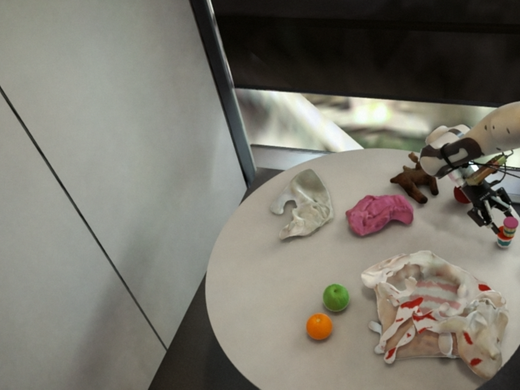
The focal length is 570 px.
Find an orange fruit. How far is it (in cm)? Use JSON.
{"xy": [315, 323], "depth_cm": 156.0}
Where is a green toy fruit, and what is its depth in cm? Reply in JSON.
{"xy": [338, 301], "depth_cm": 160.2}
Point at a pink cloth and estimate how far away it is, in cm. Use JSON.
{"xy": [370, 217], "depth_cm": 182.3}
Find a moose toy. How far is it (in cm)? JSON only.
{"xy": [418, 177], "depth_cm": 191.7}
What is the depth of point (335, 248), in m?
1.809
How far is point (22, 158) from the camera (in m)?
1.604
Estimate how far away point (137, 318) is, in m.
2.256
